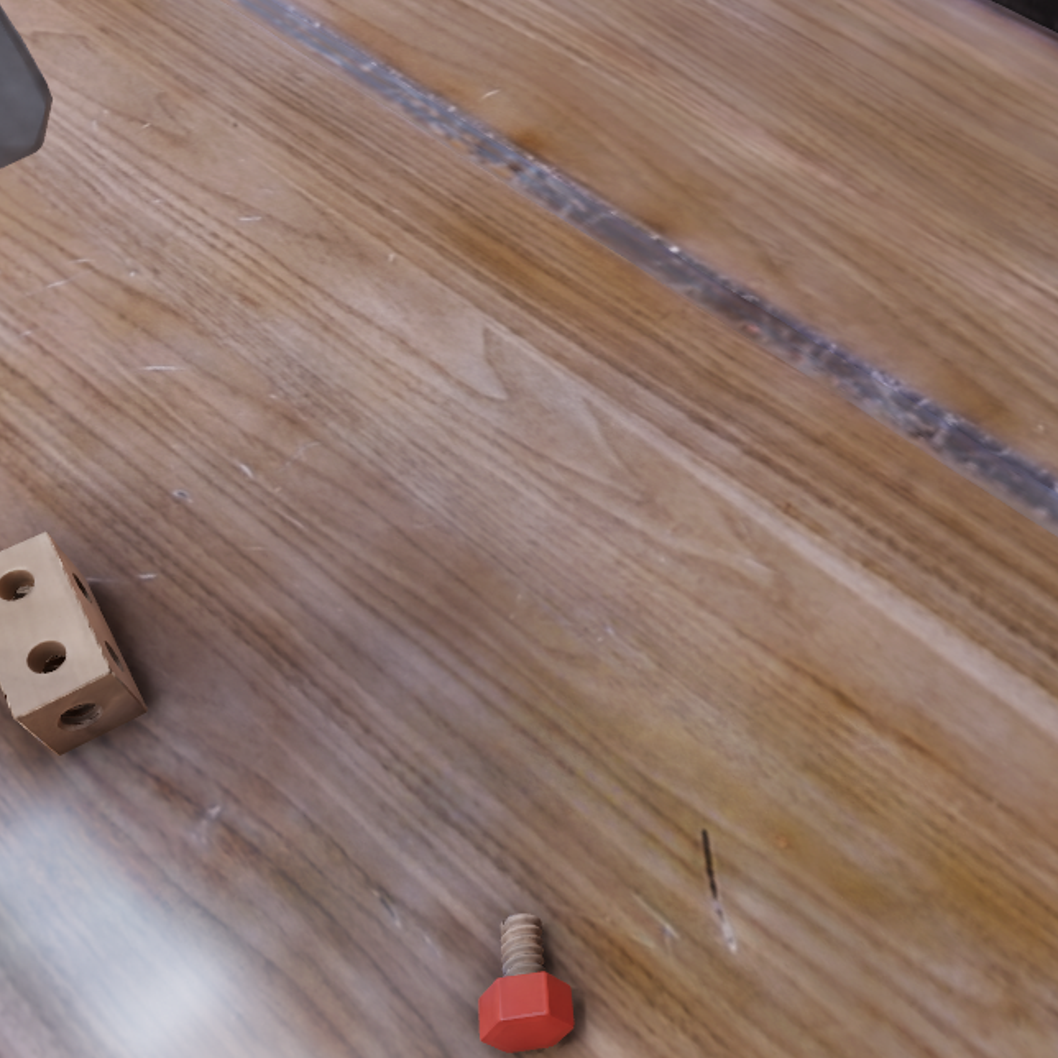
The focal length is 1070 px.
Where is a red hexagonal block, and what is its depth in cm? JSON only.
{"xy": [516, 1002], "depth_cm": 29.0}
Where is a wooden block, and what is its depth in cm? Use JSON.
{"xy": [56, 697], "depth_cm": 32.1}
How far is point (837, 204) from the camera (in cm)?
49.1
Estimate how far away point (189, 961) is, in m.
0.314
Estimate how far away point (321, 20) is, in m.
0.540
